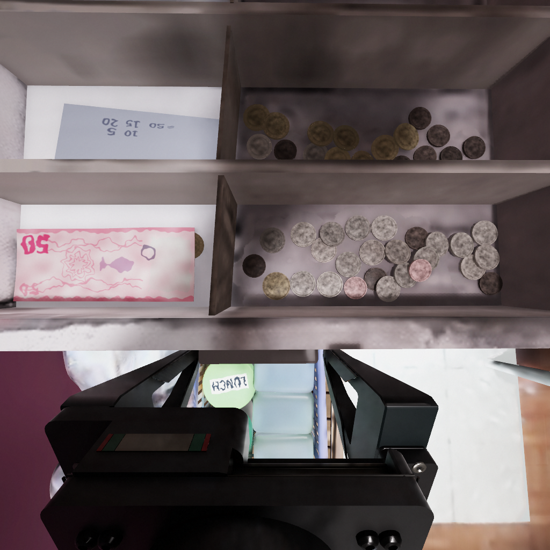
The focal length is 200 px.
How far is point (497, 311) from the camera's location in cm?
14.5

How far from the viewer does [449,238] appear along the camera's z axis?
7.27 inches

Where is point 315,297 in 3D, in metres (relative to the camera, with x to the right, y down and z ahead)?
(0.037, 0.020, 0.181)

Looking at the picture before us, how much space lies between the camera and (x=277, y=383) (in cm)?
35.5

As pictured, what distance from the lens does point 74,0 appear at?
0.14 meters

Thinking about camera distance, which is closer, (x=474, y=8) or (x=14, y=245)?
(x=474, y=8)

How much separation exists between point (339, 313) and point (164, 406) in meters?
0.13

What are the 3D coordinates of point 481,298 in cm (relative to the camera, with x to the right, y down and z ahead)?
(18.9, 2.2, 18.3)

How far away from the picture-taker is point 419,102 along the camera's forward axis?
19.0 centimetres

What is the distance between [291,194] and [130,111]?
0.557ft

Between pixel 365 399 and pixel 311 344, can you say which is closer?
pixel 365 399

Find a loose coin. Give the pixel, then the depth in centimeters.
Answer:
(382, 225), 18.2 centimeters

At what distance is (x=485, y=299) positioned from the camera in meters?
0.18

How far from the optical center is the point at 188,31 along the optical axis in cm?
14.7

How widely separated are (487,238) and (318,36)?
220mm

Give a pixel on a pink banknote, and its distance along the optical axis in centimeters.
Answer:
[76, 268], 17.6 centimeters

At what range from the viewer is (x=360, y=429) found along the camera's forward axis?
9.6 centimetres

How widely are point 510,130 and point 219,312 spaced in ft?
0.96

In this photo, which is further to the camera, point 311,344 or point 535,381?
point 535,381
